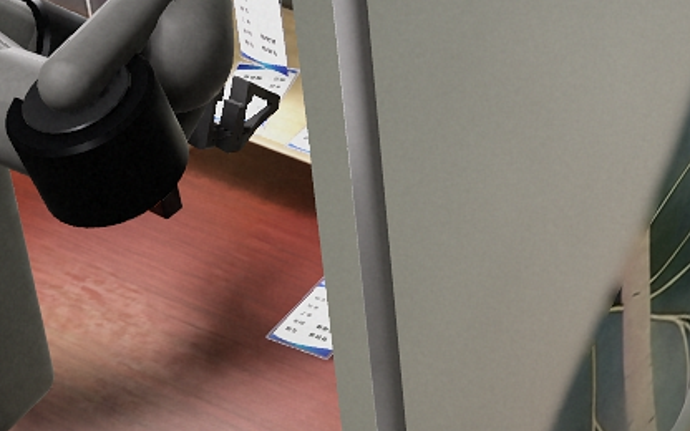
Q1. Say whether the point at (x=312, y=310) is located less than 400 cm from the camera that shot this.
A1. Yes.

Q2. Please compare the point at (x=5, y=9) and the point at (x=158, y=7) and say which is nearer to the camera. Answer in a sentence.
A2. Between the point at (x=5, y=9) and the point at (x=158, y=7), the one closer to the camera is the point at (x=158, y=7).

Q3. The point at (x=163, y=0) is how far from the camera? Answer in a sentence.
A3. The camera is separated from the point at (x=163, y=0) by 124 cm.

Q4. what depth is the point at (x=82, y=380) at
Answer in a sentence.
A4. Looking through the camera, the point at (x=82, y=380) is about 207 cm away.

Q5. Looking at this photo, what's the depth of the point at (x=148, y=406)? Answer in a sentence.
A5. Along the camera's viewing axis, the point at (x=148, y=406) is 203 cm out.

